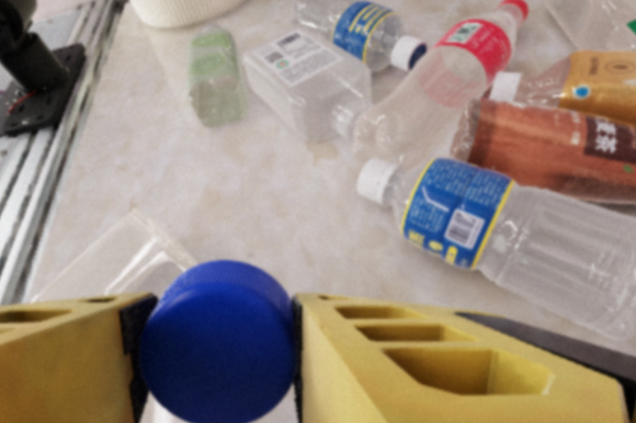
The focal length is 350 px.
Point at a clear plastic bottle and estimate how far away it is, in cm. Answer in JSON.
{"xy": [311, 68], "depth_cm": 32.4}
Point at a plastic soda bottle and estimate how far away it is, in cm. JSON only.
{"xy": [392, 138], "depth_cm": 24.6}
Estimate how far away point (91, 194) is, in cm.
35.8
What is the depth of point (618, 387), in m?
0.024
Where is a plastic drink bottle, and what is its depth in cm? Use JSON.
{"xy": [602, 277], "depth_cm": 16.4}
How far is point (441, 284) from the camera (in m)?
0.232
